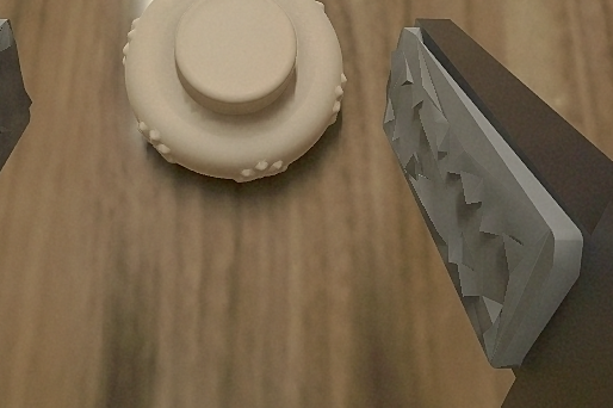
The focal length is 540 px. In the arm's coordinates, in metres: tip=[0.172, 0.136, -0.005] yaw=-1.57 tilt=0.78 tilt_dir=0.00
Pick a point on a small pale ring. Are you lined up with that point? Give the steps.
Small pale ring: pixel (198, 98)
Going straight down, the gripper lands at: (213, 140)
Gap right in the image ≈ -0.003 m
Gap up in the image ≈ 0.008 m
Image right, in the arm's axes = (cos(yaw), sin(yaw)) = (cos(-1.57), sin(-1.57)) = (0.001, -1.000)
Image up, in the arm's axes = (-sin(yaw), cos(yaw)) = (1.000, 0.001)
Move = gap right × image right + gap up × image up = -0.003 × (0.001, -1.000) + 0.008 × (1.000, 0.001) = (0.008, 0.003) m
Target = tip + move = (0.172, 0.136) + (0.008, 0.003) = (0.180, 0.139) m
Length of the move = √(0.008² + 0.003²) = 0.009 m
Lined up (within 0.02 m)? 0.009 < 0.02, so yes
